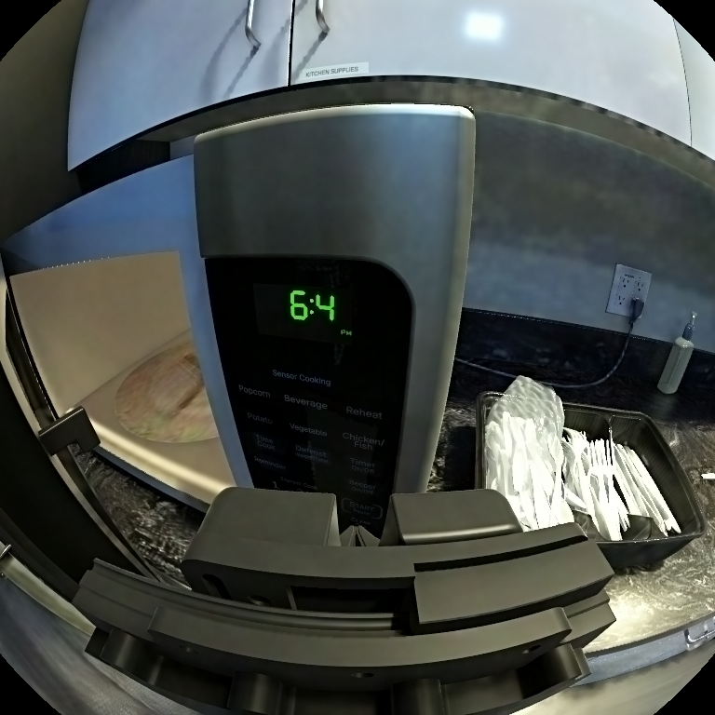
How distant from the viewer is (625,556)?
0.202 m

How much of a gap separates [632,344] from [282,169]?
0.813 meters

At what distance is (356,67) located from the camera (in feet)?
0.775

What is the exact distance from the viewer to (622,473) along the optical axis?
0.309 m

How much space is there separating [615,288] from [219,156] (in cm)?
75.7

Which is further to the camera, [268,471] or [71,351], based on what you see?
[71,351]

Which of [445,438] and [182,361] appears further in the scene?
[182,361]

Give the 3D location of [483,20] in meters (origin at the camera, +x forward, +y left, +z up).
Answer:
(0.177, -0.130, 0.348)

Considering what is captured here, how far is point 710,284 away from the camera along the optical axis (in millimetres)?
430

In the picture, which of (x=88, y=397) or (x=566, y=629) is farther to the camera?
(x=88, y=397)

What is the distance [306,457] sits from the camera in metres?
0.150

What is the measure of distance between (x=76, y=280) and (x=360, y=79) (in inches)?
20.26

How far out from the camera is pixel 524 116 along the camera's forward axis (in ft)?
1.424

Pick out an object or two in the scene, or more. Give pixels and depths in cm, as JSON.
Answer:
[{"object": "knives", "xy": [646, 511], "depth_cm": 22.9}, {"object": "soap bottle", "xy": [673, 379], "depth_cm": 49.2}]

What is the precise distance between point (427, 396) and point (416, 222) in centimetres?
6.0

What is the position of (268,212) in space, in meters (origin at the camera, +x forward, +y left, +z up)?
(0.098, 0.030, 0.049)

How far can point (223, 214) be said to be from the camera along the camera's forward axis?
10.2cm

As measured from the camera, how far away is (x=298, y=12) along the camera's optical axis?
20.7 cm
